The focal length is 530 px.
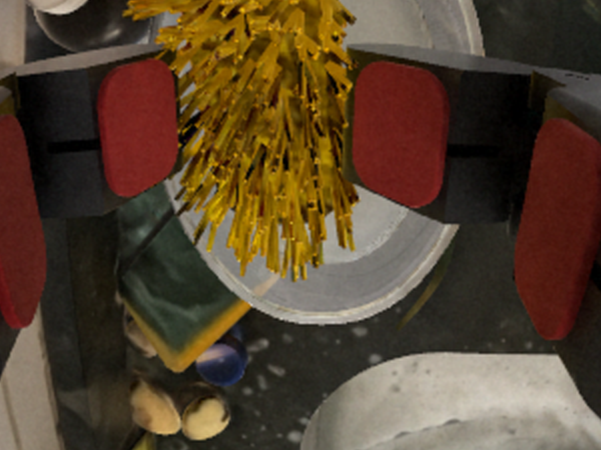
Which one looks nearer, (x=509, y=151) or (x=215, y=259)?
(x=509, y=151)

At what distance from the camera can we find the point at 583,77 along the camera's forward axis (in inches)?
4.21

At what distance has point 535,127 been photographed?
0.11 meters

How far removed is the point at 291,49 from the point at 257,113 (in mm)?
24

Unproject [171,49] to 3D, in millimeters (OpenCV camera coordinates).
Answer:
(-34, -48, 133)

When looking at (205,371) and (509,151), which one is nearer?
(509,151)

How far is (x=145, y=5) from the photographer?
0.13m

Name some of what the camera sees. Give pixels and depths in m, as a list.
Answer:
- yellow scrub brush (287, 13): 0.148 m

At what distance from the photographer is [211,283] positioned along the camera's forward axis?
0.32m

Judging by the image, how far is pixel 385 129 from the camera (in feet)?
0.42

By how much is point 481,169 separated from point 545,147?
0.04 meters

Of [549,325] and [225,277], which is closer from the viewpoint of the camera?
[549,325]

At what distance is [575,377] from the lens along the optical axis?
0.233 ft

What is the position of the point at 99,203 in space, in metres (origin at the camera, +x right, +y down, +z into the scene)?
(-0.050, -0.006, 0.126)

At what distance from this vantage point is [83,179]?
122mm

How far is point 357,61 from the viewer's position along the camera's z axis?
13.3 cm

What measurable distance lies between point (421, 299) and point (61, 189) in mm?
251

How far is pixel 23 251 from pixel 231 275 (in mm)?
169
